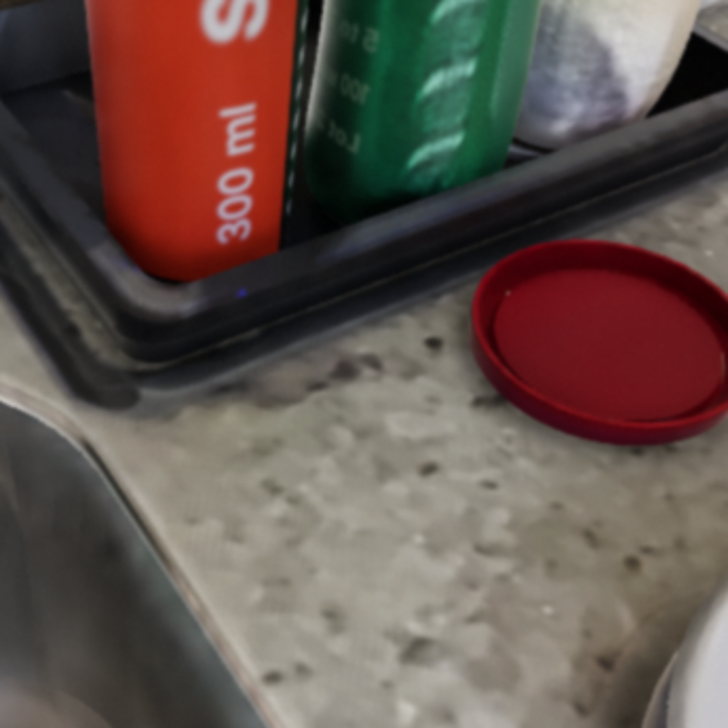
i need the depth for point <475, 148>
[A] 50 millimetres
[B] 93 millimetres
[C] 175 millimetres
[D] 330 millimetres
D
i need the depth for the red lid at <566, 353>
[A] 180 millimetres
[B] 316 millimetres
B
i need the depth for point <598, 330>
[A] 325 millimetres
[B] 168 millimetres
A
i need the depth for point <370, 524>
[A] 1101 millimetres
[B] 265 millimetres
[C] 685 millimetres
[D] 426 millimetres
B
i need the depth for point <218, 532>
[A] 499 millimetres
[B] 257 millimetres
B
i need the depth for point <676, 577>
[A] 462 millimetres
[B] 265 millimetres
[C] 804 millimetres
B
